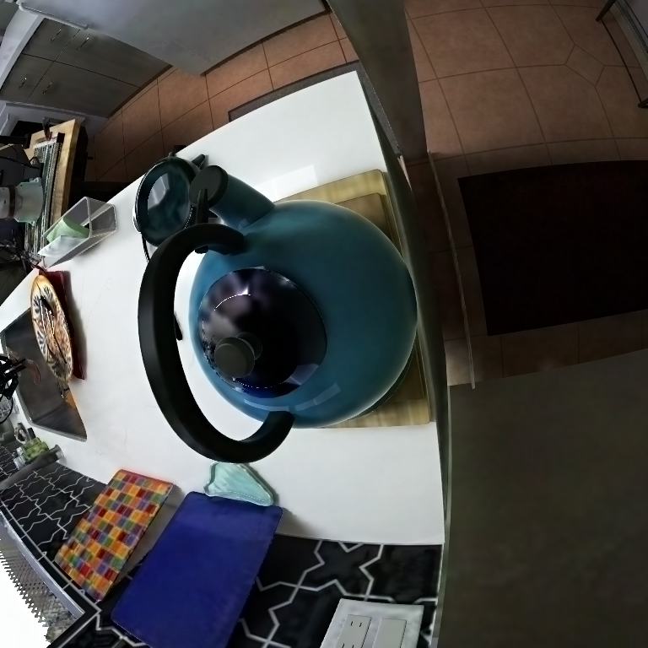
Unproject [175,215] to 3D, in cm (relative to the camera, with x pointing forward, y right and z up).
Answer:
(38.6, -19.9, 14.5)

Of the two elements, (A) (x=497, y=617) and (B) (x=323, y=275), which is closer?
(B) (x=323, y=275)

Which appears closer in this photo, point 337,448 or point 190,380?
point 337,448

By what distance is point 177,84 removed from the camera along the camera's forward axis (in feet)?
4.372

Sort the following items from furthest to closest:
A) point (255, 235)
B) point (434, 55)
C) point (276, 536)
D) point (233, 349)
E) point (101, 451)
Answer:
point (434, 55) → point (101, 451) → point (276, 536) → point (255, 235) → point (233, 349)

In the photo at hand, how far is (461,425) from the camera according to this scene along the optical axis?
0.941 meters

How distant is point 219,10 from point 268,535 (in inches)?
66.44

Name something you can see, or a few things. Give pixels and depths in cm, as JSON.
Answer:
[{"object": "multicolour checkered board", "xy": [98, 573], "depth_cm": 37.3}, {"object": "blue kettle", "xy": [379, 336], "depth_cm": 21.9}, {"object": "kettle lid", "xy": [260, 335], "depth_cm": 20.9}, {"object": "blue cutting board", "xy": [234, 536], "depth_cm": 43.8}, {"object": "clear plastic bin", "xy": [94, 214], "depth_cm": 40.5}, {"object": "pale teal slab", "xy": [241, 478], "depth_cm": 48.6}]

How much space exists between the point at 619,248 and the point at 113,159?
8.946 ft

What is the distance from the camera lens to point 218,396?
1.518 feet

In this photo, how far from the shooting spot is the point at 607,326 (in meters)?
0.965

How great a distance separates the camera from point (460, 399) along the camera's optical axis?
1.114 metres

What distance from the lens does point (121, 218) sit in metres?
0.456

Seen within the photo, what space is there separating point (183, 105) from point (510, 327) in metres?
1.906

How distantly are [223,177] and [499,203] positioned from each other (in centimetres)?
114.9

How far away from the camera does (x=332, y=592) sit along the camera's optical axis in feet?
1.161

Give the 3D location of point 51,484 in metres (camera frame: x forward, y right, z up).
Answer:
(0.728, -0.928, -0.546)

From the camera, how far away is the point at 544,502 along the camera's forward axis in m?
0.516
